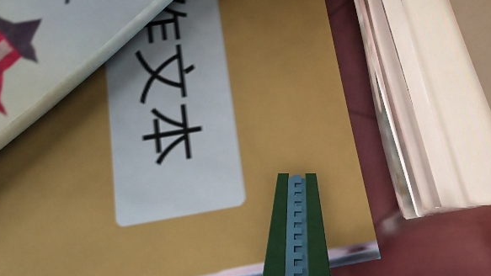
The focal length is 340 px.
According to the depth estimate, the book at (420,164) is 129 mm from the camera.
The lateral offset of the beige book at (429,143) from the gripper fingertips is 46 mm to the right.
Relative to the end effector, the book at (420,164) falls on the right.
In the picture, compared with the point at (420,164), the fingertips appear lower.
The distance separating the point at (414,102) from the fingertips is 56 mm.
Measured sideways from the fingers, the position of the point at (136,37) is 71 mm to the left.
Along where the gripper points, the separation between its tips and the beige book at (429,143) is 15 mm.
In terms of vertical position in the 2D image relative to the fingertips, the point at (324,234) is further down.
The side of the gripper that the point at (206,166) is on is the left.
